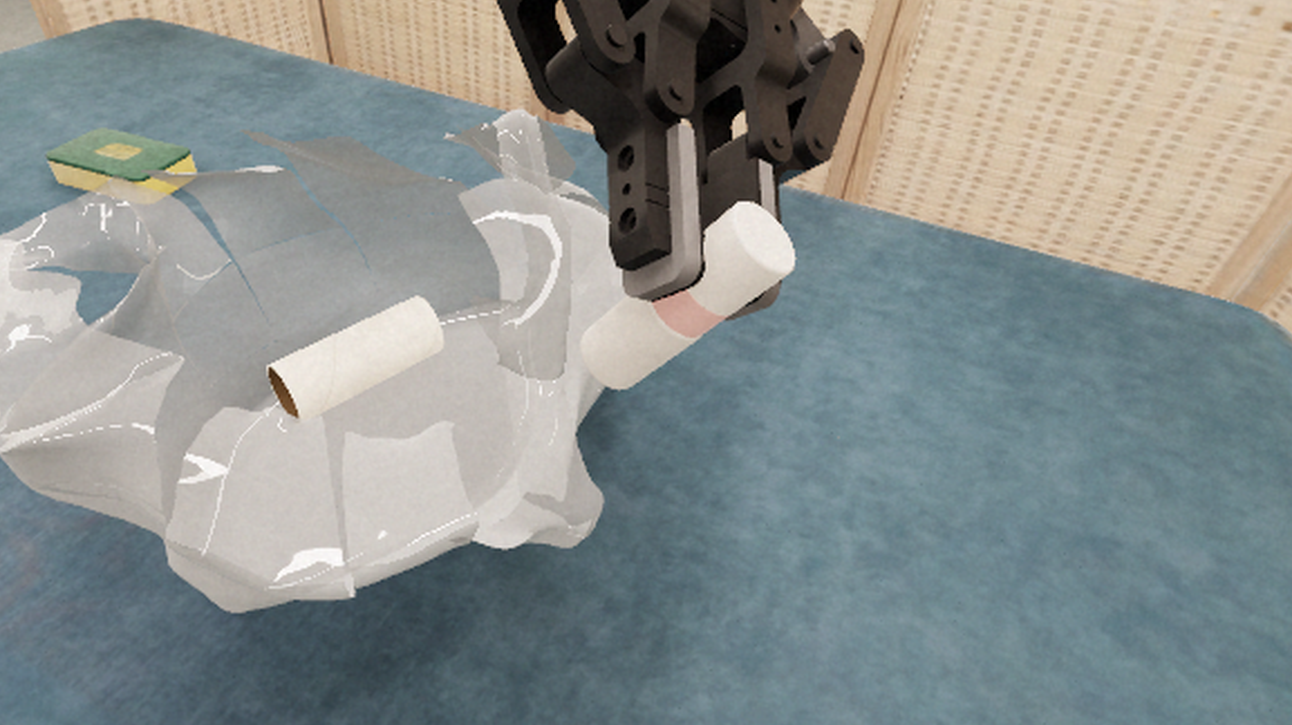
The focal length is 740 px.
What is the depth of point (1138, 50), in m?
0.849
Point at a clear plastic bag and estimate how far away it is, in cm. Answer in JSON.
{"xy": [218, 479], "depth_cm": 31.5}
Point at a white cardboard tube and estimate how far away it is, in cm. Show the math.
Position in the image: (359, 354)
Endpoints: (277, 397), (437, 317)
Apparent span = sqrt((437 - 277)^2 + (397 - 317)^2) = 179 px
Actual span: about 11.6 cm
Distance from the camera = focal length * actual span / apparent span = 740 * 11.6 / 179 = 48.0 cm
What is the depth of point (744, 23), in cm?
19.7
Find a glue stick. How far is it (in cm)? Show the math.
Position in the image: (625, 334)
Endpoints: (595, 377), (780, 223)
Apparent span = sqrt((780 - 595)^2 + (377 - 223)^2) = 241 px
Actual span: about 6.2 cm
Distance from the camera = focal length * actual span / apparent span = 740 * 6.2 / 241 = 19.0 cm
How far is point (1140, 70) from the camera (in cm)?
85.8
